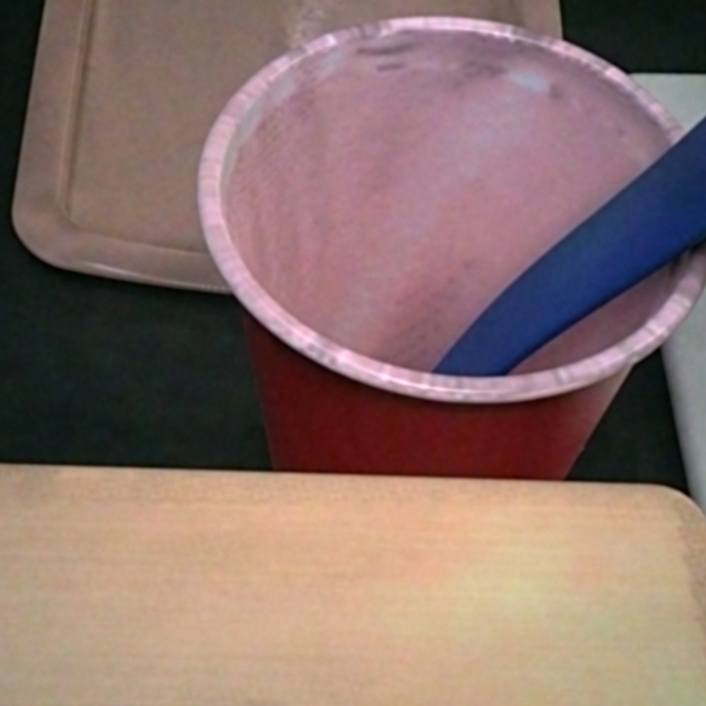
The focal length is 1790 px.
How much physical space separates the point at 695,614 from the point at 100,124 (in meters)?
0.272

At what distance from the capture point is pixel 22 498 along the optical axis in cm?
29.3

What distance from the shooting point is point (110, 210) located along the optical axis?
0.484 meters

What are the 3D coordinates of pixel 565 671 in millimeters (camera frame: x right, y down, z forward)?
(33, 50, 280)

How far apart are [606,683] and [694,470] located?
16.6cm

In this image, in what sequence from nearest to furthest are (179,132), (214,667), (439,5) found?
(214,667) → (179,132) → (439,5)

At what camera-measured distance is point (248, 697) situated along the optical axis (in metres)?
0.274

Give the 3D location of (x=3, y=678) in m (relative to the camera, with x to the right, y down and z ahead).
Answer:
(-0.053, 0.050, 0.273)

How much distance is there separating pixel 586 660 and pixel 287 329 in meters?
0.078

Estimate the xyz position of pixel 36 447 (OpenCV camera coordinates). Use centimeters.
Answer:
(-7.7, 2.3, 43.8)

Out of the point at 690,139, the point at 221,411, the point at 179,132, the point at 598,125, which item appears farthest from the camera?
the point at 179,132

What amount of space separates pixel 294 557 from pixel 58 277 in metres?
0.202

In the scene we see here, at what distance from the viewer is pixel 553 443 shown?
1.129ft

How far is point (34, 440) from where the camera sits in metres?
0.439

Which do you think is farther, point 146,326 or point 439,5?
point 439,5

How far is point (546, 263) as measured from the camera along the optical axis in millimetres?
364

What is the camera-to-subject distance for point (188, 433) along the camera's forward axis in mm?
444

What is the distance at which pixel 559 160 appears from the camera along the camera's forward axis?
37.7 cm

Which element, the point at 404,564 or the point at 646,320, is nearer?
the point at 404,564

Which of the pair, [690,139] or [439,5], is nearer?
[690,139]

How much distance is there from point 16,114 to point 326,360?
9.00 inches

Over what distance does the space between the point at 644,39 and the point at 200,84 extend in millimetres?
137

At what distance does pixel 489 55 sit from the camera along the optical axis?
0.369 meters
